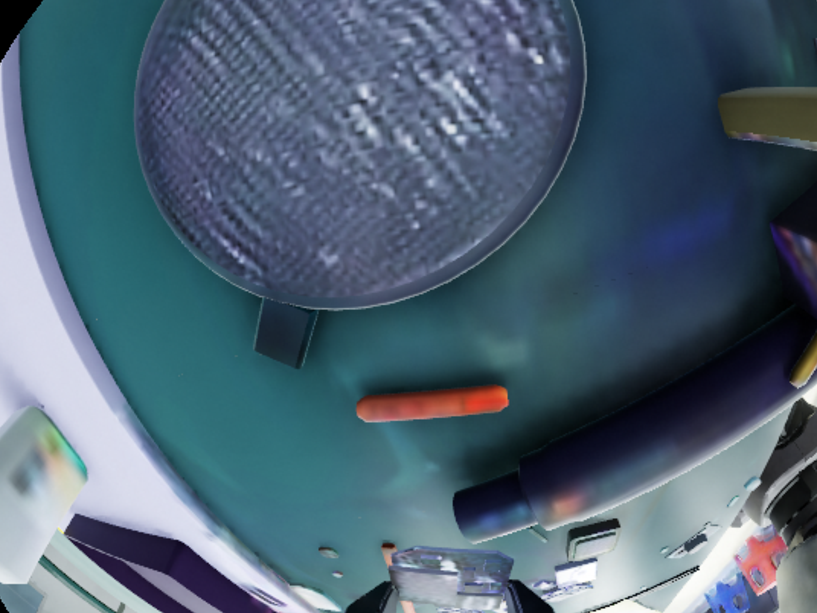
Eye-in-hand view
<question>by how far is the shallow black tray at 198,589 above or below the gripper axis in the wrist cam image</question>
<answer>The shallow black tray at 198,589 is 11.0 cm down.</answer>
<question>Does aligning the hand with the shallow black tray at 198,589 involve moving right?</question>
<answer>No</answer>
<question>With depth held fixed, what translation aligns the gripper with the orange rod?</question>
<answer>1.8 cm left and 4.4 cm up should do it.</answer>
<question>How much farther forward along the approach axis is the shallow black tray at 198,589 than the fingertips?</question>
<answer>5.6 cm from the fingertips.</answer>
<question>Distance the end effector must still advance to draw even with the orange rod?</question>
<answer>About 3.2 cm.</answer>
